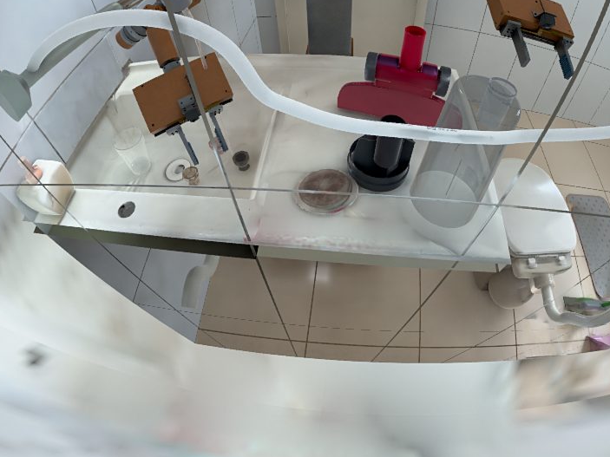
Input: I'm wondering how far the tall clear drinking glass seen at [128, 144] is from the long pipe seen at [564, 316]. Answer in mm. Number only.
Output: 1394
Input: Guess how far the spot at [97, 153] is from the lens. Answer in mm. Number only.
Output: 701
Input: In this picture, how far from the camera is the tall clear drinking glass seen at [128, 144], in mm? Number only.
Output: 688
